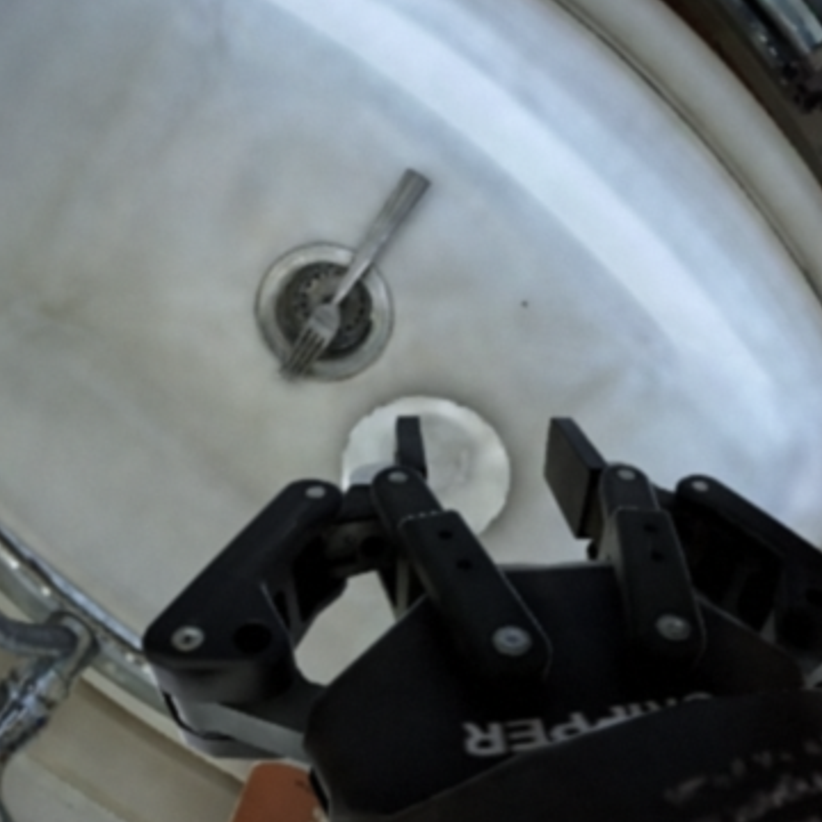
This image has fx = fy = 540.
So if I just push forward from here, do I pass within 3 cm of the silver fork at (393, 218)? Write 1 for yes and 0 for no. 0
Gripper needs to go left or right to reach point (718, 62)? Reply in plain English. The lateral correction needed for point (718, 62) is to the right.
What is the forward (approach-axis) distance from the jaw tips to the silver fork (cm)? Reply in plain English. Ignoring sideways offset, the silver fork is ahead of the fingertips along the gripper's axis by 27 cm.
After a 20 cm push forward along its pointing axis, is the end effector still shy of point (718, 62)? Write 1 for yes and 0 for no. 0
